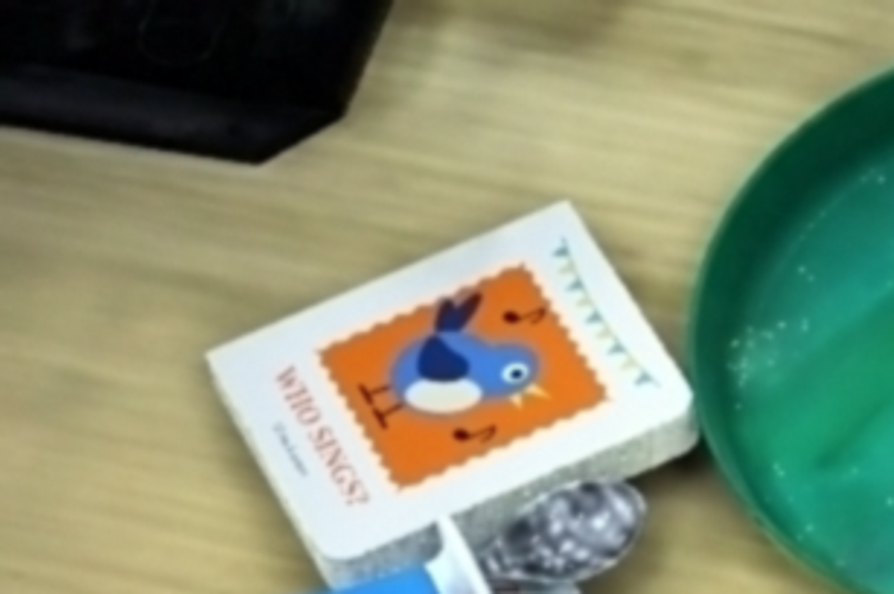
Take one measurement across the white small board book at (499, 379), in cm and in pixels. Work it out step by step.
Real span ≈ 10.0 cm
Edge pixels: (268, 479), (643, 318)
Span in pixels = √((643 − 268)² + (479 − 318)²) = 408 px
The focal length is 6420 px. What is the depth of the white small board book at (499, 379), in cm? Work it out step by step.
Distance from the camera = focal length × real span / span in pixels = 6420 × 10.0 / 408 = 157.4 cm
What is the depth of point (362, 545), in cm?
153.4
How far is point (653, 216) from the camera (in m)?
1.62
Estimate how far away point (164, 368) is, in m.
1.60
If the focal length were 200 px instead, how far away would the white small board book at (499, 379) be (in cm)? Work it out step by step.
Distance from the camera = focal length × real span / span in pixels = 200 × 10.0 / 408 = 4.9 cm
